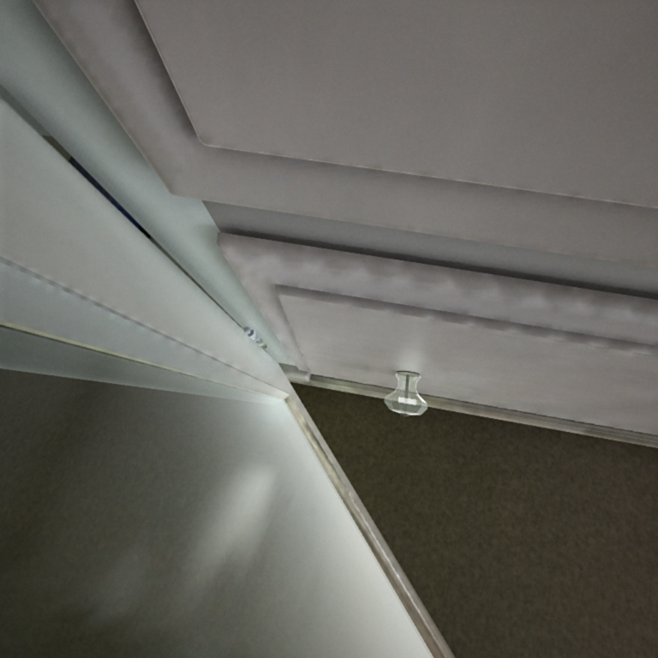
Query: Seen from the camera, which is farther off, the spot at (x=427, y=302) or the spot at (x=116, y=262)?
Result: The spot at (x=427, y=302).
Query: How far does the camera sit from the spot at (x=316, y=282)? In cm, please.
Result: 9.9 centimetres.
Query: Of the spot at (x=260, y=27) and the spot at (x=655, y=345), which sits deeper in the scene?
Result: The spot at (x=655, y=345).
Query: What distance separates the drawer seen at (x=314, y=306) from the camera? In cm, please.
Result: 11.1 centimetres.
